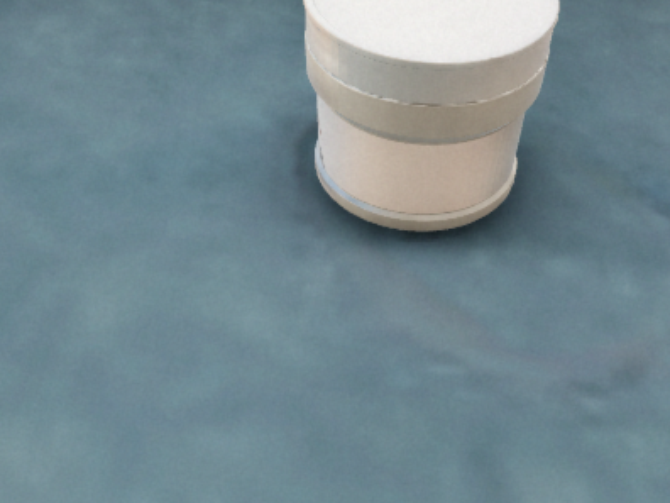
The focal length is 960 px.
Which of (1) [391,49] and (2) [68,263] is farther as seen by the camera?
(2) [68,263]

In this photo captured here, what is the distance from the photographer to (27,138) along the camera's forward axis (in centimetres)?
23.9

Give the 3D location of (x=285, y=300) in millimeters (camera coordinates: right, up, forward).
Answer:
(-10, -10, 201)

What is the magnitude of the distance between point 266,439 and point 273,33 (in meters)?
0.14

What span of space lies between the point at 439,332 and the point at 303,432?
0.04 meters

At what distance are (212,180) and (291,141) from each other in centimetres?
2.4

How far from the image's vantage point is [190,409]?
18.1cm

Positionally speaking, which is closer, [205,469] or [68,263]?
[205,469]

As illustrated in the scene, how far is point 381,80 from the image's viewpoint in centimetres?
18.8

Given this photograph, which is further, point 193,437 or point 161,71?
point 161,71

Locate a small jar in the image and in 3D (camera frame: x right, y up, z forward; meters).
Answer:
(461, 154), at (0.027, 0.020, 0.202)

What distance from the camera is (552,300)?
0.20 m

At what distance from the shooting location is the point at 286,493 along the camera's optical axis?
168mm

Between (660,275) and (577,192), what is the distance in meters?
0.03

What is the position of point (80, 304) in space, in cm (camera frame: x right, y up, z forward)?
(-5.3, -1.1, 20.0)

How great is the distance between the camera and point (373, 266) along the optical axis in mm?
209

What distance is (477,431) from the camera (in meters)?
0.18

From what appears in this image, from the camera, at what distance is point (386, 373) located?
0.616 feet
